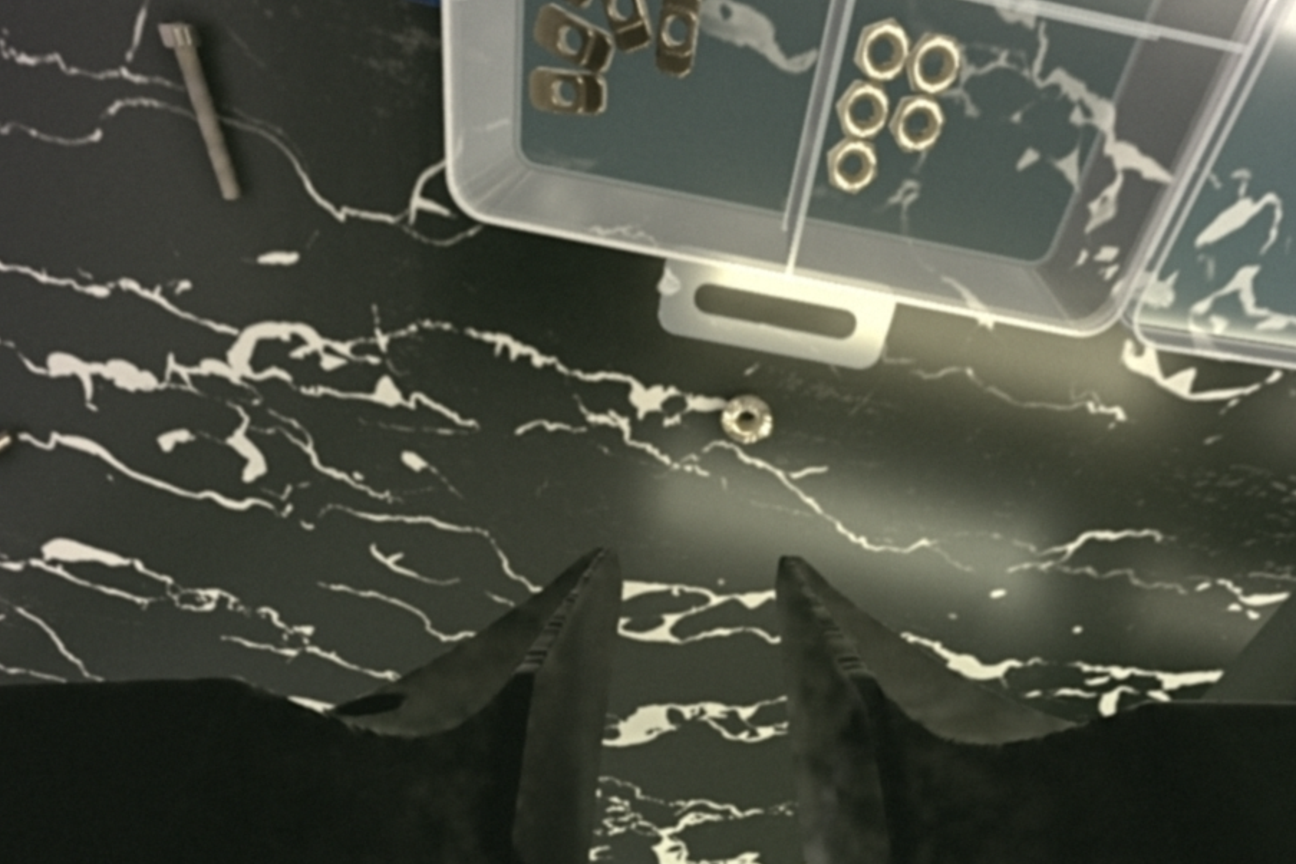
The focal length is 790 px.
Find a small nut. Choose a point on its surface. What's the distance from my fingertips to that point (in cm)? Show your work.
Where the fingertips would meet: pixel (696, 547), depth ≈ 14.3 cm
Small nut: pixel (886, 72), depth ≈ 15.7 cm
Forward = object depth - fingertip depth = 15.7 - 14.3 = 1.4 cm
Right of the fingertips ≈ 3.8 cm
Down from the fingertips ≈ -9.5 cm
Total distance = √(forward² + right² + down²) = √(1.4² + 3.8² + (-9.5)²) = 10.3 cm
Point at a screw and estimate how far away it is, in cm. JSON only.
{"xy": [188, 39], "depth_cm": 16.2}
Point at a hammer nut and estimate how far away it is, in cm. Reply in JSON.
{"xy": [553, 38], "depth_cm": 15.6}
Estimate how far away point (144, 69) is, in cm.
17.1
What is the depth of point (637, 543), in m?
0.237
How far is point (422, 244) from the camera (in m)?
0.189
